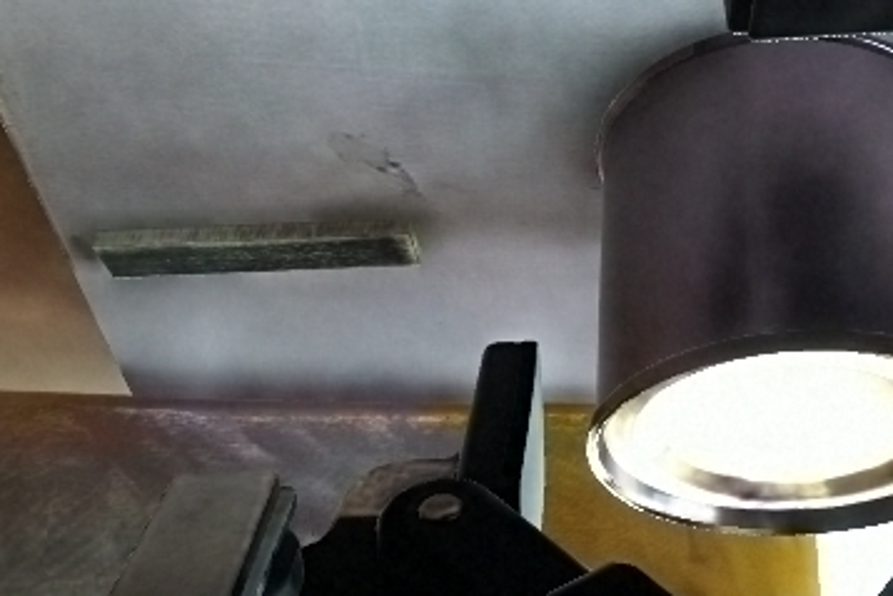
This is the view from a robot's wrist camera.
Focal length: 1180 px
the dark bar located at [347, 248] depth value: 0.213m
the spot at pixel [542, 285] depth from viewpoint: 0.229m
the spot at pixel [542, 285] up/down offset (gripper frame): down: 0.012m
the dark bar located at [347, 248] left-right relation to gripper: left
